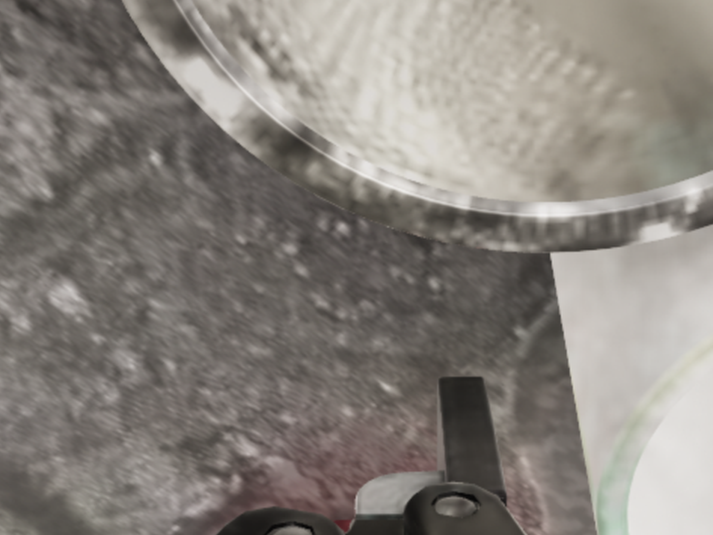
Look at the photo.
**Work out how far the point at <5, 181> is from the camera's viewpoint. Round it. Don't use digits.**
nine inches

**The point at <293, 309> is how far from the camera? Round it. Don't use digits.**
ten inches

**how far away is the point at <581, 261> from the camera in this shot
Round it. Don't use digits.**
seven inches

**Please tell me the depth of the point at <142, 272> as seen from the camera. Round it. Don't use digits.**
ten inches

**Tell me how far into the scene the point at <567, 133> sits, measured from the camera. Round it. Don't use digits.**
six inches

